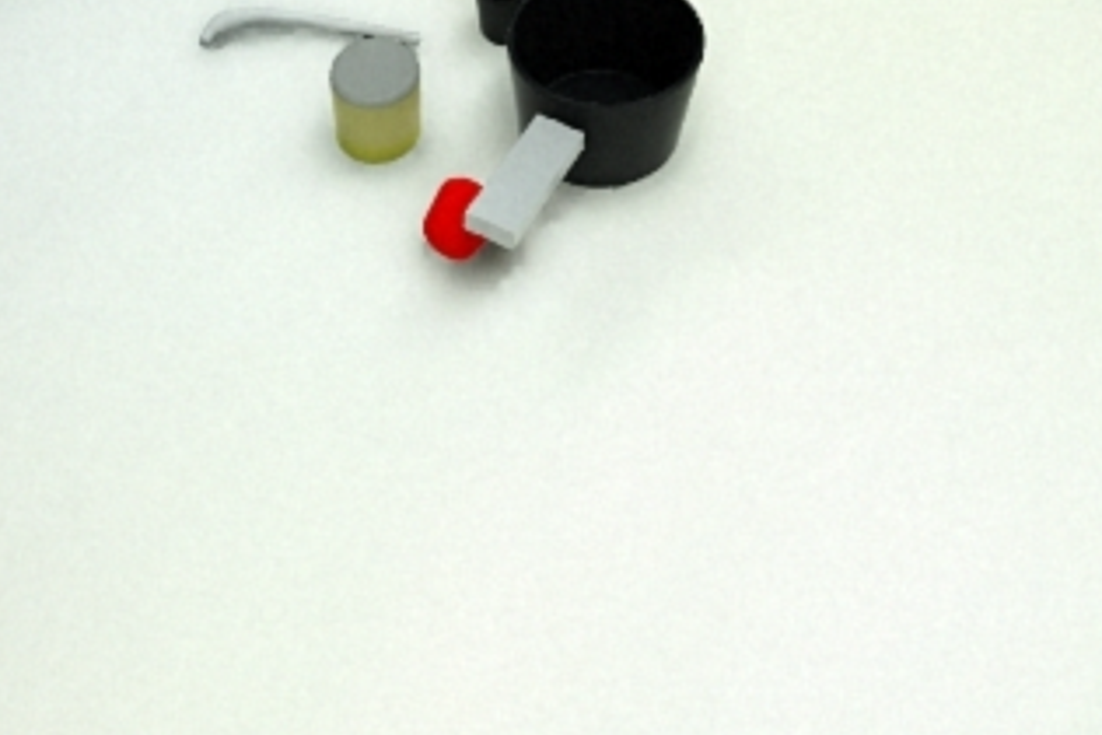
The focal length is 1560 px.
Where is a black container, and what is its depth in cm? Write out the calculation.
Pixel: (624, 33)
Endpoints: (514, 97), (681, 135)
Apparent size = √((681 - 514)² + (135 - 97)²) = 171 px
Actual size ≈ 8.9 cm
Depth = focal length × actual size / apparent size = 1560 × 8.9 / 171 = 81.2 cm
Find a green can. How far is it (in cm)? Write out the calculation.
Pixel: (383, 96)
Endpoints: (371, 38), (380, 164)
Apparent size = √((380 - 371)² + (164 - 38)²) = 126 px
Actual size ≈ 6.3 cm
Depth = focal length × actual size / apparent size = 1560 × 6.3 / 126 = 78.0 cm
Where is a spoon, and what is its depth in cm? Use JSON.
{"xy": [239, 19], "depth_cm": 84.5}
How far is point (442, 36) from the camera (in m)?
0.86
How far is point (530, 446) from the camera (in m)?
0.73
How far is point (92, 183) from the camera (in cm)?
79.2
